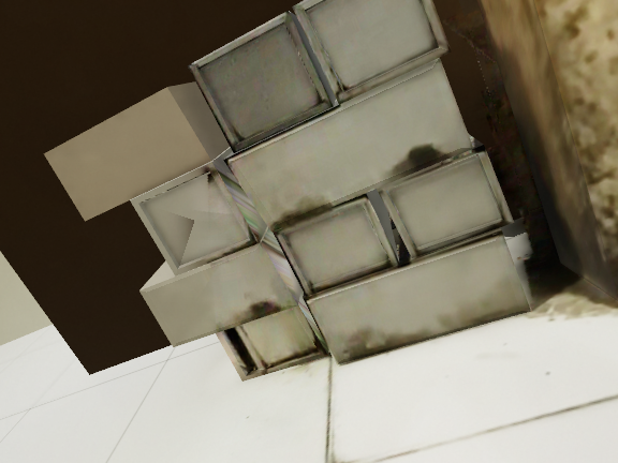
Range to the grey rectangular box seen at column 417, row 213?
Answer: 18.4 inches
Would you say the spot at pixel column 378, row 154 or the spot at pixel column 71, row 125 is farther from the camera?
Answer: The spot at pixel column 71, row 125
What's the distance to the spot at pixel column 532, row 68 from the camera position?
Answer: 15.8 inches
How much is the distance from the spot at pixel column 599, row 282 to the grey rectangular box seen at column 417, row 213?
Answer: 7.4 inches
For the spot at pixel column 391, row 256 and the spot at pixel column 421, row 48, whose distance to the camera is larger?
Answer: The spot at pixel column 391, row 256
